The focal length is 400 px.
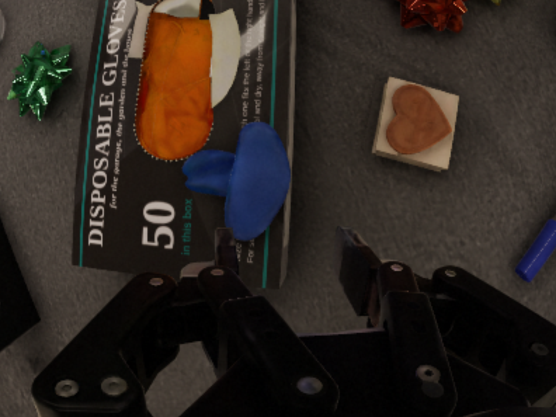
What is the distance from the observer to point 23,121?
29.1 centimetres

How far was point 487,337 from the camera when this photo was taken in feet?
0.36

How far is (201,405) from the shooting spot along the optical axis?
0.237 ft

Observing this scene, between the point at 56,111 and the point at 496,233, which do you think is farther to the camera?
the point at 56,111

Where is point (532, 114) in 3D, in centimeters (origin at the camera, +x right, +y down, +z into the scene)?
(19.7, -6.9, 26.1)

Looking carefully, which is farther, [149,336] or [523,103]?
[523,103]

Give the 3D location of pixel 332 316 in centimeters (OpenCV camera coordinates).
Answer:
(3.8, 7.4, 26.9)

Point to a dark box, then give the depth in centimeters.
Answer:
(111, 191), 22.3 centimeters

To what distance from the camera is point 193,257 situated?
0.22 metres

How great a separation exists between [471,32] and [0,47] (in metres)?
0.41

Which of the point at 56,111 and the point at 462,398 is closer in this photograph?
the point at 462,398

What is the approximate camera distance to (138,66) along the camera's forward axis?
221 millimetres

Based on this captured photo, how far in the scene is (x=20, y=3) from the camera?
0.970 ft

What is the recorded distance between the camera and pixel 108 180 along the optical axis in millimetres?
224

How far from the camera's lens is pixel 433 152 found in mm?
247

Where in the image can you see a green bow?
[38,68]

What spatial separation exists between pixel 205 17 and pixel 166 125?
0.232 feet

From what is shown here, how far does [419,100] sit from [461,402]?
209 mm

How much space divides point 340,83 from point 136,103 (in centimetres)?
13.9

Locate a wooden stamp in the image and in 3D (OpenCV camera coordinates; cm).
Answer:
(398, 134), at (7.7, -4.6, 24.5)
